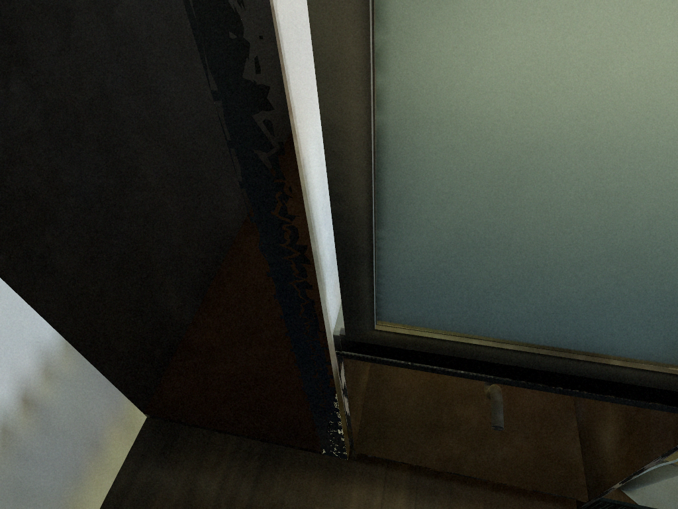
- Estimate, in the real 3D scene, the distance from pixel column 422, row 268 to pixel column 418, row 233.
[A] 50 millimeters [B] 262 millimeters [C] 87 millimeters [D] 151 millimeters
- [C] 87 millimeters
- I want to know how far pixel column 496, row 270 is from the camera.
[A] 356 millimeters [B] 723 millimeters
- [B] 723 millimeters
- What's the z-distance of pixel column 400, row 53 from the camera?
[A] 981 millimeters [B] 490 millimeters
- [B] 490 millimeters
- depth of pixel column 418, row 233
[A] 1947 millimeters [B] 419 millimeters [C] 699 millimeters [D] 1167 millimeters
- [C] 699 millimeters
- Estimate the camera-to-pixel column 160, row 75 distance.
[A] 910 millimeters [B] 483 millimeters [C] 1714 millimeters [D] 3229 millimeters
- [C] 1714 millimeters
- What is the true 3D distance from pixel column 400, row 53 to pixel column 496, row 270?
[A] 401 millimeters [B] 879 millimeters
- [A] 401 millimeters
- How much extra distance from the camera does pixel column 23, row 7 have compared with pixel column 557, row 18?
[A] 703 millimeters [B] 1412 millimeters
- [A] 703 millimeters
